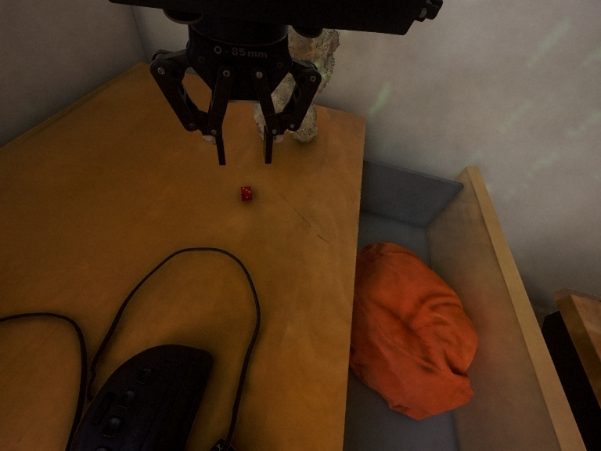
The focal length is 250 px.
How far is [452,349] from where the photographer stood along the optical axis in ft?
1.109

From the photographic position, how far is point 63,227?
11.25 inches

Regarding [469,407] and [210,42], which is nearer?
[210,42]

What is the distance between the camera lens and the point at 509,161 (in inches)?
23.82

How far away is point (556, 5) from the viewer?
39.8cm

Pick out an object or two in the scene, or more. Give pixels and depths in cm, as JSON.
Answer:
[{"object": "orange cloth", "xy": [393, 355], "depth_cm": 34.3}]

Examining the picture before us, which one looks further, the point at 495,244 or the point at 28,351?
the point at 495,244

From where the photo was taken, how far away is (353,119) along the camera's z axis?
52.5 cm

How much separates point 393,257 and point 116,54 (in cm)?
68.1

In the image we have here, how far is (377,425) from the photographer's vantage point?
0.404m

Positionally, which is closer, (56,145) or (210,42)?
(210,42)

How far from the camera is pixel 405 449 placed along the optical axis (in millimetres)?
391

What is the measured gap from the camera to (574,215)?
0.680 m

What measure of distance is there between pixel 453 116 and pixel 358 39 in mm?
264

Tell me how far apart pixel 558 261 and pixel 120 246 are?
117.6 centimetres

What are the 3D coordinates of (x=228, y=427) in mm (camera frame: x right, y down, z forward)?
(-58, 162, 202)

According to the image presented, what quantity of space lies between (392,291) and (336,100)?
1.432ft

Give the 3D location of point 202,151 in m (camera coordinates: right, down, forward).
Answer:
(-0.155, -0.117, 0.397)
